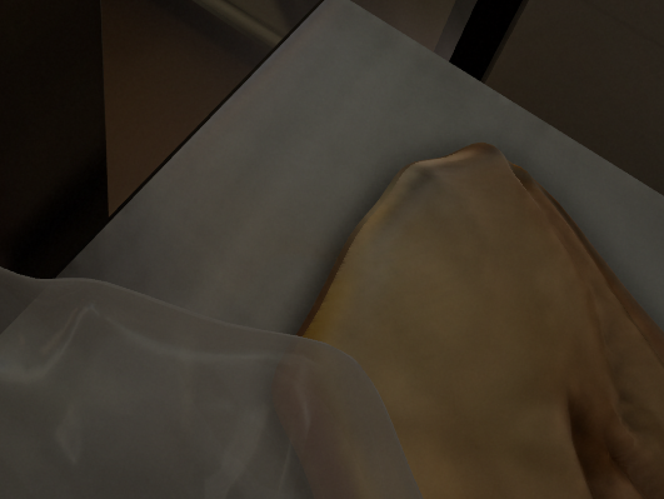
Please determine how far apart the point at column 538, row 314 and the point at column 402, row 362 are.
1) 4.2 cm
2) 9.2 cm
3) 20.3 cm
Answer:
1
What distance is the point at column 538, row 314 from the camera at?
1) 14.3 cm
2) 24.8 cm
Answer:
2
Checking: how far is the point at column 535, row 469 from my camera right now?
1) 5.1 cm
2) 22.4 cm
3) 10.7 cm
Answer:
2
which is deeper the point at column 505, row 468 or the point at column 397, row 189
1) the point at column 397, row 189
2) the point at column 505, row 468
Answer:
1
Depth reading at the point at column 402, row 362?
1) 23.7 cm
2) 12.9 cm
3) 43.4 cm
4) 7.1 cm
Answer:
1
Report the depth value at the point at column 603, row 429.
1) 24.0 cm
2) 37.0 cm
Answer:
1
